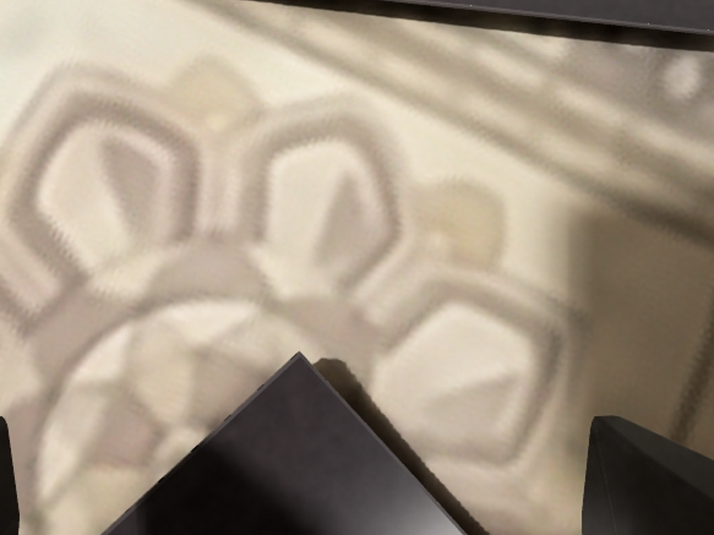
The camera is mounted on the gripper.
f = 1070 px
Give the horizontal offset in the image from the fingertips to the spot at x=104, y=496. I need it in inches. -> Approximately 1.2 in left.
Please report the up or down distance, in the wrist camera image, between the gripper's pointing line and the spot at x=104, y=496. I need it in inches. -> The spot at x=104, y=496 is 1.4 in down.
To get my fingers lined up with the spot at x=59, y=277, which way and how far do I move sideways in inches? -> I'd say 1.6 in left.
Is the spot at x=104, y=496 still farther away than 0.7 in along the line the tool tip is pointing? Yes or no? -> Yes.
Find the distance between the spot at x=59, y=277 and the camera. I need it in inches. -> Approximately 6.8 in.
